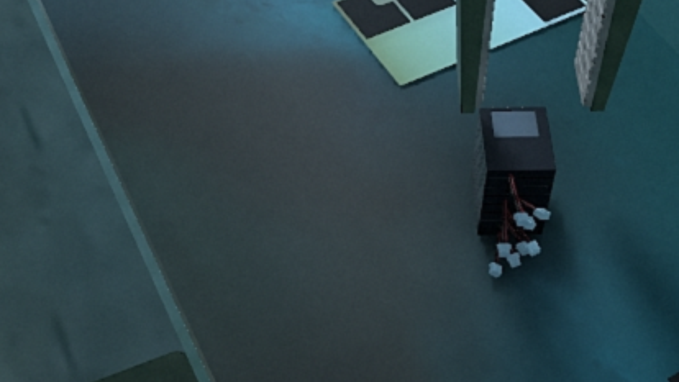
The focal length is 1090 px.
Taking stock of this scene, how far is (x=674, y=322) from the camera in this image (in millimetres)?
386

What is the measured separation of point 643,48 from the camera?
1.561 ft

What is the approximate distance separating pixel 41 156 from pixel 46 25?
97.0 centimetres

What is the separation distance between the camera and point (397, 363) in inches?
14.87

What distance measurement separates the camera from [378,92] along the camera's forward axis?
461 millimetres

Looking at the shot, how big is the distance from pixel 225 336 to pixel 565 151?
0.157m

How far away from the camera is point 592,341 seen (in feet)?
1.253

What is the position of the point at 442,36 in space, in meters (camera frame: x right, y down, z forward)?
(0.045, -0.068, 0.479)

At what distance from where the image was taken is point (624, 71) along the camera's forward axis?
467mm

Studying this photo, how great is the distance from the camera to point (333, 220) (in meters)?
0.418

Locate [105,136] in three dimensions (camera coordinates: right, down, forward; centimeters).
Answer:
(-9.5, -2.2, 44.7)

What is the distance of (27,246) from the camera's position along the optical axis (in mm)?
1342

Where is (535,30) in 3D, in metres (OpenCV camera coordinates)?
(0.087, -0.071, 0.481)

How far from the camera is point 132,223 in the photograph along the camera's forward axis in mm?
448
